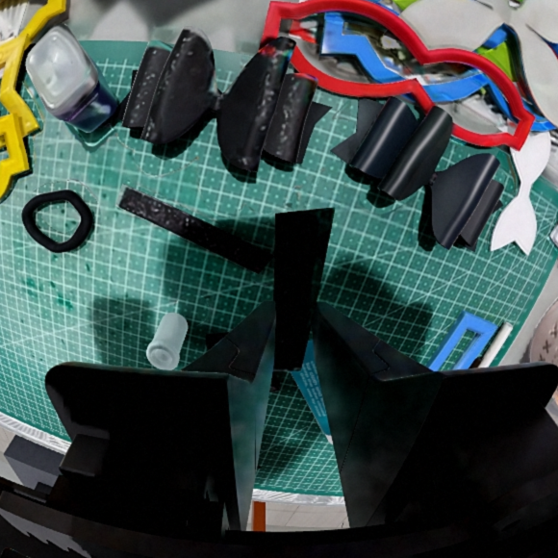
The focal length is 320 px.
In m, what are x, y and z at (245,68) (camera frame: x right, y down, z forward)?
(-0.013, -0.086, 0.113)

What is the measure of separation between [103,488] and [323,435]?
203 mm

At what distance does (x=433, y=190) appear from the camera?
0.14 metres

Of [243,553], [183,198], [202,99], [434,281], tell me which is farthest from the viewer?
[434,281]

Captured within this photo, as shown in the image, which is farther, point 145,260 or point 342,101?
point 145,260

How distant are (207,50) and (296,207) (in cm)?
8.1

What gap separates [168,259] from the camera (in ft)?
0.51

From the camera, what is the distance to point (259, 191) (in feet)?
0.47

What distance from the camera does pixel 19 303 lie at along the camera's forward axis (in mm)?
162

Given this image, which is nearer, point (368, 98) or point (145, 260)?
point (368, 98)

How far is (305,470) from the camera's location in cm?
23.3

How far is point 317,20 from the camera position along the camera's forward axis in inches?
4.49

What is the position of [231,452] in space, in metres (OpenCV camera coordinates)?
(-0.007, 0.025, 0.043)

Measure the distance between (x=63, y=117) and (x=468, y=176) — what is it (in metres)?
0.17

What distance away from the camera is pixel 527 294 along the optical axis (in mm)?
173

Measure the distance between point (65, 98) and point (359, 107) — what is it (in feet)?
0.40

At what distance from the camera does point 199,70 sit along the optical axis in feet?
0.36
